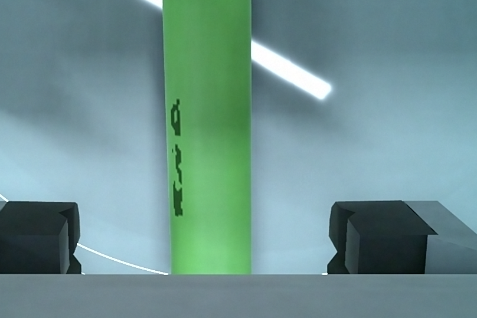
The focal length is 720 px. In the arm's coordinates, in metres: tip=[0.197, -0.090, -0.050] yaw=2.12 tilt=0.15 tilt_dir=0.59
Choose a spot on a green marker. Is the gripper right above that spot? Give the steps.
Green marker: pixel (223, 153)
Where the gripper would land: (200, 197)
Error right in the picture: about 0.003 m
Error up in the picture: about 0.007 m
Picture right, in the arm's axes = (cos(yaw), sin(yaw)) = (cos(2.12), sin(2.12)) = (-0.522, 0.853)
Picture up, in the arm's axes = (-sin(yaw), cos(yaw)) = (-0.853, -0.522)
Move = error right * picture right + error up * picture up = 0.003 * (-0.522, 0.853) + 0.007 * (-0.853, -0.522) = (-0.008, -0.001) m
Goal = tip + move = (0.197, -0.090) + (-0.008, -0.001) = (0.189, -0.091) m
Distance to move = sqrt((-0.008)^2 + (-0.001)^2) = 0.008 m
Lined up (within 0.02 m)? 0.008 < 0.02, so yes
